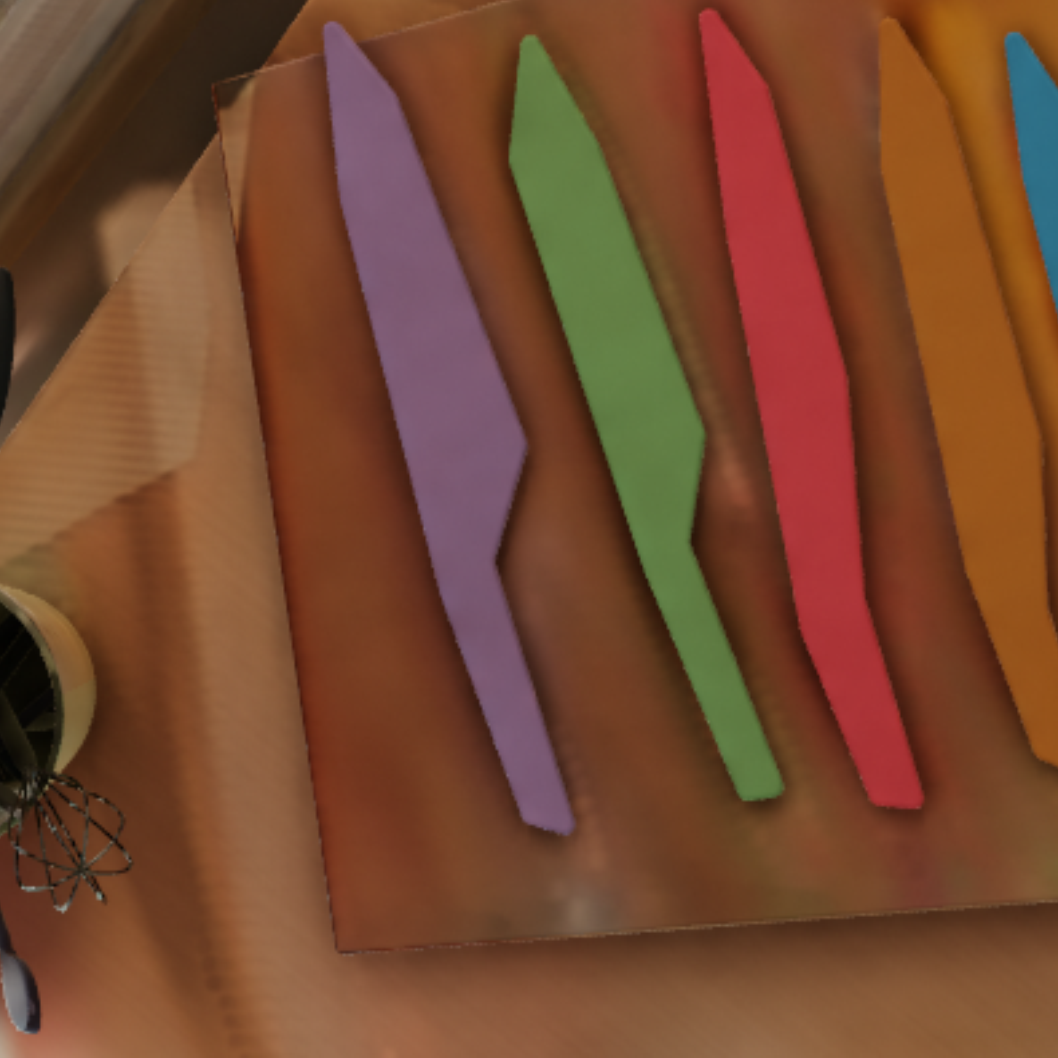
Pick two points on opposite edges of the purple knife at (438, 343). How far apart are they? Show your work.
Real size ≈ 34.0 cm
Edge pixels: (365, 56), (564, 835)
Size in the image = √((564 − 365)² + (835 − 56)²) = 804 px
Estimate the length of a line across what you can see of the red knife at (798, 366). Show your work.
Real size ≈ 32.3 cm
Edge pixels: (738, 43), (880, 805)
Size in the image = √((880 − 738)² + (805 − 43)²) = 775 px
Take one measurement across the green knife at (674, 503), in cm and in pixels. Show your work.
Real size ≈ 33.4 cm
Edge pixels: (521, 43), (773, 797)
Size in the image = √((773 − 521)² + (797 − 43)²) = 795 px
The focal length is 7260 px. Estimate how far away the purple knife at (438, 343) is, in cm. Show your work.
Depth = focal length × real size ÷ size in the image = 7260 × 34.0 ÷ 804 = 307.0 cm
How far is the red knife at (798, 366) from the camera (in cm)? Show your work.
Depth = focal length × real size ÷ size in the image = 7260 × 32.3 ÷ 775 = 302.6 cm
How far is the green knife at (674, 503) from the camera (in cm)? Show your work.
Depth = focal length × real size ÷ size in the image = 7260 × 33.4 ÷ 795 = 305.0 cm
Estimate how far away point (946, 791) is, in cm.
302.6
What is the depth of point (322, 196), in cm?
310.7
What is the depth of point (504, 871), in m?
3.081
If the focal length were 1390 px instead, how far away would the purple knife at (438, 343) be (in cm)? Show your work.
Depth = focal length × real size ÷ size in the image = 1390 × 34.0 ÷ 804 = 58.8 cm
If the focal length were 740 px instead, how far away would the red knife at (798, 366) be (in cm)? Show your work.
Depth = focal length × real size ÷ size in the image = 740 × 32.3 ÷ 775 = 30.8 cm
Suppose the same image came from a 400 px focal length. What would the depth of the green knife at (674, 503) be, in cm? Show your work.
Depth = focal length × real size ÷ size in the image = 400 × 33.4 ÷ 795 = 16.8 cm
